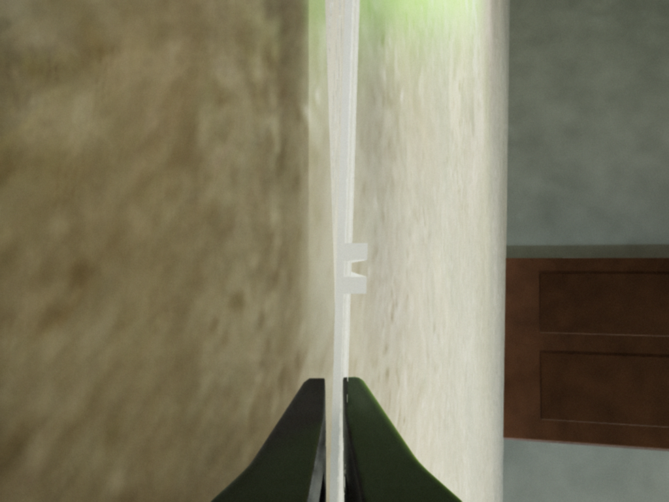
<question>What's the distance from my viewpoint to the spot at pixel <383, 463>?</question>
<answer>78 mm.</answer>
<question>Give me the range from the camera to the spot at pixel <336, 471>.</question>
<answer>96 mm.</answer>
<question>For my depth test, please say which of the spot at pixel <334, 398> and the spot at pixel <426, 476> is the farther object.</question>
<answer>The spot at pixel <334, 398>.</answer>
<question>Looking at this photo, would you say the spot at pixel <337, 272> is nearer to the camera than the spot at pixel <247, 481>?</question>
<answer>Nope.</answer>
